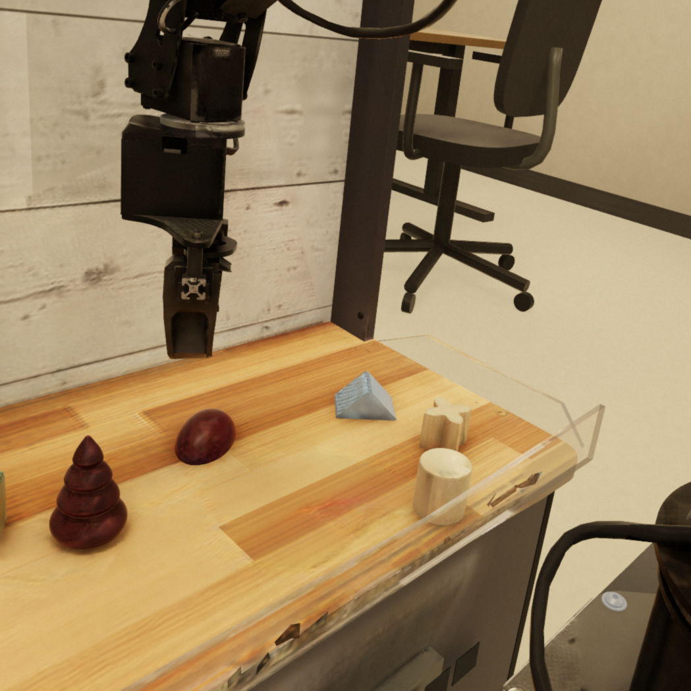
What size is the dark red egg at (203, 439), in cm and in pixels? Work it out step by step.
Physical span ~ 4.0 cm
Edge pixels: (181, 461), (228, 415)
Span in pixels = sqrt((228 - 181)**2 + (461 - 415)**2) = 66 px
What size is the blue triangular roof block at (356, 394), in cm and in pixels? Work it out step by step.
Physical span ~ 3.8 cm
Edge pixels: (335, 394), (390, 396)
Span in pixels = sqrt((390 - 335)**2 + (396 - 394)**2) = 55 px
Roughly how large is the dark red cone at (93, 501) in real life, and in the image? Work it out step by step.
Physical span ~ 4.0 cm
Edge pixels: (77, 549), (107, 463)
Span in pixels = sqrt((107 - 77)**2 + (549 - 463)**2) = 91 px
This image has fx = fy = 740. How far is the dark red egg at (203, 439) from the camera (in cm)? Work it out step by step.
Depth = focal length * physical span / span in pixels = 740 * 4.0 / 66 = 44.8 cm
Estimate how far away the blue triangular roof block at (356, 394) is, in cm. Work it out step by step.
Depth = focal length * physical span / span in pixels = 740 * 3.8 / 55 = 51.1 cm
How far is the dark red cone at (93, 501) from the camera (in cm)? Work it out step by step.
Depth = focal length * physical span / span in pixels = 740 * 4.0 / 91 = 32.5 cm
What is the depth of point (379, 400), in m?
0.484
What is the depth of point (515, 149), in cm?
204.8
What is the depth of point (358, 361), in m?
0.563
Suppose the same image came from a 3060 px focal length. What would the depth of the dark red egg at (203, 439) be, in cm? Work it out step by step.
Depth = focal length * physical span / span in pixels = 3060 * 4.0 / 66 = 185.5 cm
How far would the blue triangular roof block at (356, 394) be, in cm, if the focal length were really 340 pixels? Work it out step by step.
Depth = focal length * physical span / span in pixels = 340 * 3.8 / 55 = 23.5 cm
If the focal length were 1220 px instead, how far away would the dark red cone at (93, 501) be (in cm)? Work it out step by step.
Depth = focal length * physical span / span in pixels = 1220 * 4.0 / 91 = 53.6 cm
